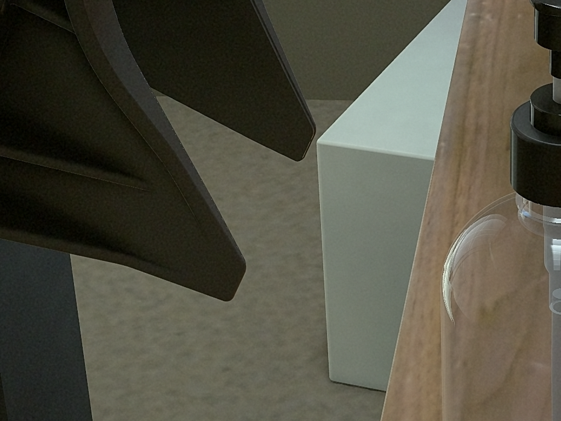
Q1. From this vantage point, how far off is the spot at (428,232)?
1. 1.30 m
2. 2.10 m
3. 0.80 m
4. 0.49 m
A1. 3

Q2. Which is the closer of the two, the spot at (246,62) or the spot at (363,155)?
1. the spot at (246,62)
2. the spot at (363,155)
A2. 1

Q3. If I'm looking through this camera, how far away is the spot at (125,305)?
1. 3.75 m
2. 2.34 m
A3. 2

Q4. How far into the scene is the spot at (366,237), counting from the camera?
1. 3.24 m
2. 2.06 m
3. 5.10 m
A4. 2

Q5. Tell me the distance from the viewpoint to the spot at (204,279).
1. 0.47 m
2. 0.88 m
A5. 1

Q6. The spot at (279,386) — depth?
1. 10.13 m
2. 1.01 m
3. 4.70 m
4. 2.18 m
A6. 4

Q7. Please give distance of the spot at (279,386) from the spot at (428,232).
1. 0.27 m
2. 0.47 m
3. 0.81 m
4. 1.40 m
A7. 4

Q8. How much is the distance from the spot at (204,279) to the spot at (125,305)?
1. 0.42 m
2. 1.88 m
3. 4.01 m
4. 0.88 m
A8. 2

